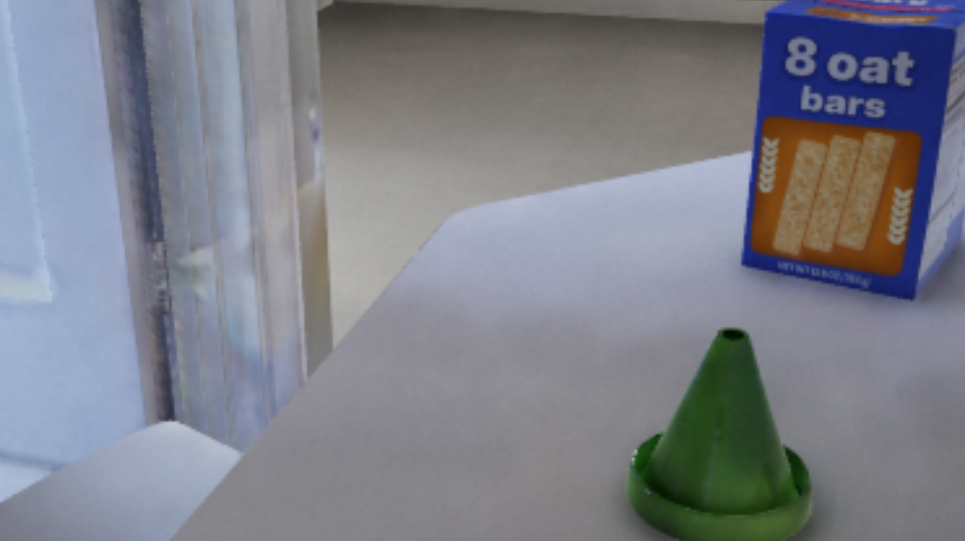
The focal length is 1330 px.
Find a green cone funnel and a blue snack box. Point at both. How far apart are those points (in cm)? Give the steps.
Green cone funnel: at (677, 474), depth ≈ 49.6 cm
Blue snack box: at (828, 118), depth ≈ 65.3 cm
Difference across the image ≈ 19.4 cm
Depth difference = 65.3 - 49.6 = 15.7 cm
Straight-line distance = √(difference across the image² + depth difference²) = √(19.4² + 15.7²) = 25.0 cm
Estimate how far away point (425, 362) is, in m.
0.629
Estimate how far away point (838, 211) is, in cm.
66.9
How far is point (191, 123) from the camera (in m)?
1.631
